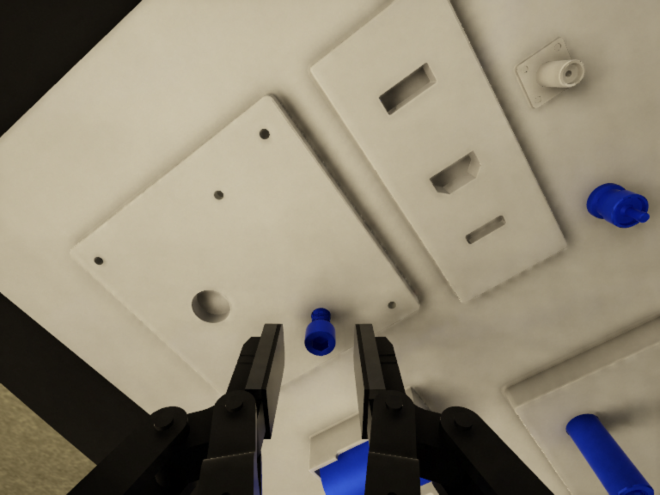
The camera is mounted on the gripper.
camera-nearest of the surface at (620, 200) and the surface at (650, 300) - the surface at (620, 200)
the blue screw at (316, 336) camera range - 15.2 cm
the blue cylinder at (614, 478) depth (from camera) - 16.2 cm
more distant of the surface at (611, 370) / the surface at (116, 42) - the surface at (611, 370)
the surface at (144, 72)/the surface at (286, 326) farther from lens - the surface at (286, 326)
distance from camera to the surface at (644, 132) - 14.6 cm
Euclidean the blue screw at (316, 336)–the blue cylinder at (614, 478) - 14.2 cm
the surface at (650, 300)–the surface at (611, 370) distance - 3.8 cm
